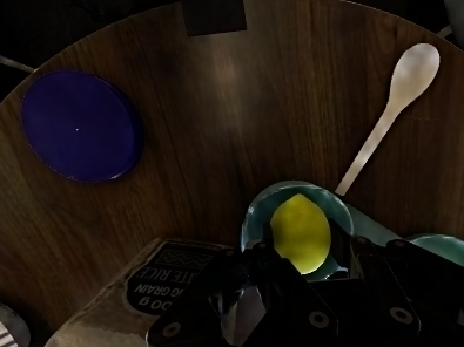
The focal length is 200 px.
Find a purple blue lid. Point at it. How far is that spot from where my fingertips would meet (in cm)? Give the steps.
Where the fingertips would meet: at (297, 230), depth ~ 16.7 cm
Purple blue lid: at (98, 117), depth ~ 17.2 cm
Forward = object depth - fingertip depth = 17.2 - 16.7 = 0.5 cm
Right of the fingertips ~ -16.6 cm
Down from the fingertips ~ -9.4 cm
Distance = sqrt(forward**2 + right**2 + down**2) = sqrt(0.5**2 + (-16.6)**2 + (-9.4)**2) = 19.1 cm
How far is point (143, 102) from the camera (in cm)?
18.5
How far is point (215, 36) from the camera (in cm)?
17.4
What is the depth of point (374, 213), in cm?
22.3
